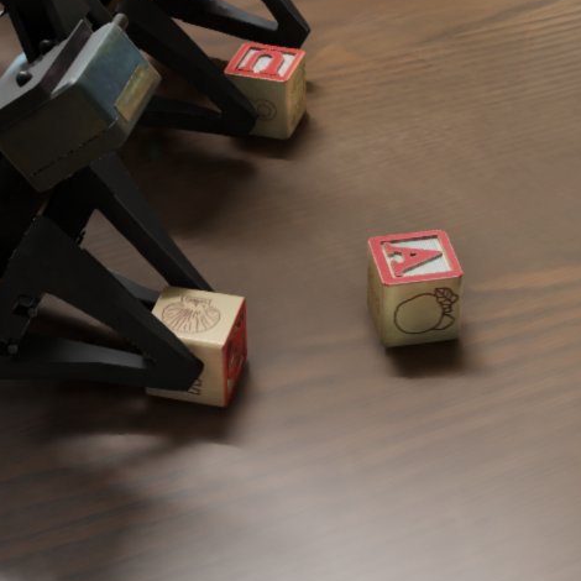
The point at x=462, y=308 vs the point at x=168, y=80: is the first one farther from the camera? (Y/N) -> N.
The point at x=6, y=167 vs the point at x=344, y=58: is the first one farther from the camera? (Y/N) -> N.
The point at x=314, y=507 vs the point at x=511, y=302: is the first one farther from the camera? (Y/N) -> N.
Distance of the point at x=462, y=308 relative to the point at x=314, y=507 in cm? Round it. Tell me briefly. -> It's about 12 cm.
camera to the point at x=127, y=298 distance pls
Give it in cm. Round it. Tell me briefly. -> About 48 cm.
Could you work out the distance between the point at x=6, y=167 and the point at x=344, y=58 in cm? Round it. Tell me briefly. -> It comes to 27 cm.
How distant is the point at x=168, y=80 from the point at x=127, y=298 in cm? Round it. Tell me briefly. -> Roughly 24 cm.
